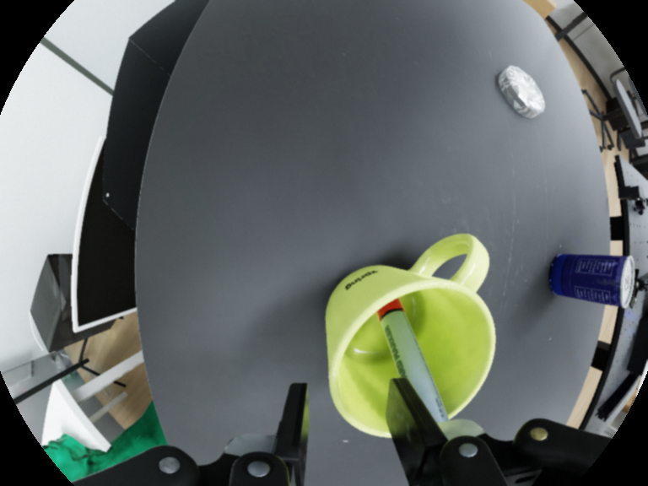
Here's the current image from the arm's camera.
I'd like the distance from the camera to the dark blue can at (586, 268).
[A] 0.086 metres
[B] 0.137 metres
B
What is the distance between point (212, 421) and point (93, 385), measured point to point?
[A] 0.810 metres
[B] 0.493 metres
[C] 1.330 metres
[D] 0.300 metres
B
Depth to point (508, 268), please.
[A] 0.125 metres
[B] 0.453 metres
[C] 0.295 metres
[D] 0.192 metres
D
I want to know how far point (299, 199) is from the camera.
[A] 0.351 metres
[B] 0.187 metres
B
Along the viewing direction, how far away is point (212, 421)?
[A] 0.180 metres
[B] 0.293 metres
A
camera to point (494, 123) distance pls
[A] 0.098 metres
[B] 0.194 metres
B
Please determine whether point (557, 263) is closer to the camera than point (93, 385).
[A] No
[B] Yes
B
